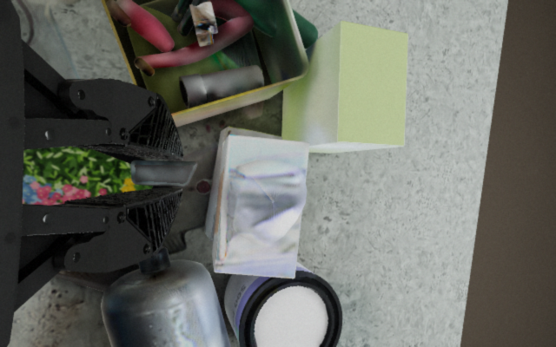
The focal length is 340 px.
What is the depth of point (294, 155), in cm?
26.0
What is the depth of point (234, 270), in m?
0.246
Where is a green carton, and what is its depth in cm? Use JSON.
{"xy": [354, 59], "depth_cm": 25.3}
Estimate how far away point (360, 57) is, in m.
0.255
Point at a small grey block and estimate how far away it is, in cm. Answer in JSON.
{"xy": [150, 173], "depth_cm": 19.4}
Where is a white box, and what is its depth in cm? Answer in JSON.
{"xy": [263, 222], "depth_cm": 24.6}
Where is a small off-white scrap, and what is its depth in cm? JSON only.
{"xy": [202, 31], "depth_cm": 26.9}
